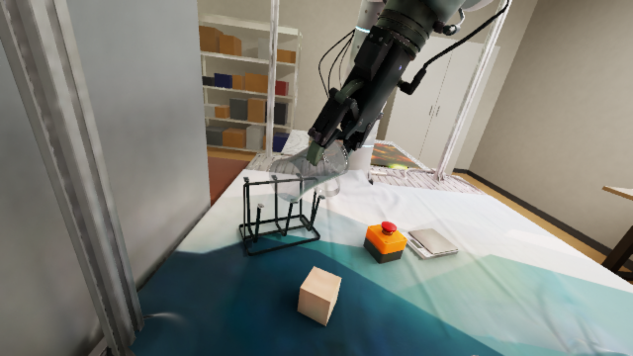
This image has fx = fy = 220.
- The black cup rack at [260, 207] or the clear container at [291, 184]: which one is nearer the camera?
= clear container
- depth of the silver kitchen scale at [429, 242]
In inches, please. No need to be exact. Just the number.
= 25
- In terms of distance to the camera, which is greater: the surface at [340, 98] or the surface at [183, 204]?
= surface at [183, 204]
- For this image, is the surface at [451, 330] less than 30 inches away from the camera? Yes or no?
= yes
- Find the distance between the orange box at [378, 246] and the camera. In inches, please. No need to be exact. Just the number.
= 22
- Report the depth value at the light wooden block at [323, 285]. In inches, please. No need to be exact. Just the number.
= 16
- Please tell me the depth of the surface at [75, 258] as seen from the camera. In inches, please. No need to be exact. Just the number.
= 12
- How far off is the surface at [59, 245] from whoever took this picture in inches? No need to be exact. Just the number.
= 11
